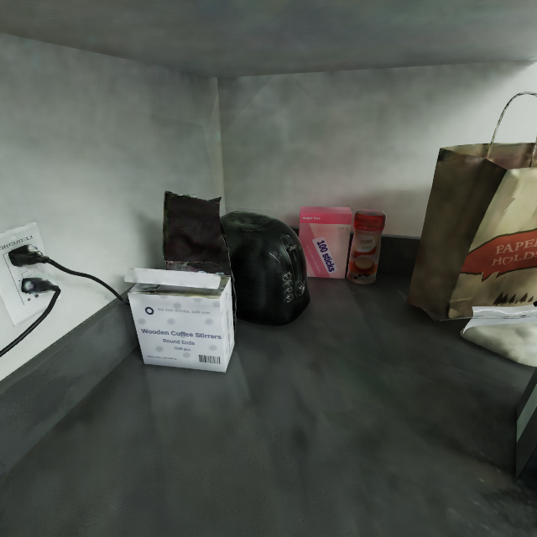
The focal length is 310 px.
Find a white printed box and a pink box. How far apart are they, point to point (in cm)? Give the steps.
White printed box: at (164, 299), depth ~ 46.3 cm
Pink box: at (327, 223), depth ~ 73.2 cm
Difference in the image plane ~ 34.1 cm
Depth difference = 73.2 - 46.3 = 26.9 cm
Straight-line distance = sqrt(difference in the image plane**2 + depth difference**2) = sqrt(34.1**2 + 26.9**2) = 43.4 cm
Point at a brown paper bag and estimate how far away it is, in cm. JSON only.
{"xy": [477, 235], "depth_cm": 47.3}
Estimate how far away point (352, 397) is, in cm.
46.2
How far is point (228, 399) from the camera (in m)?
0.46
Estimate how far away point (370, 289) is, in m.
0.74
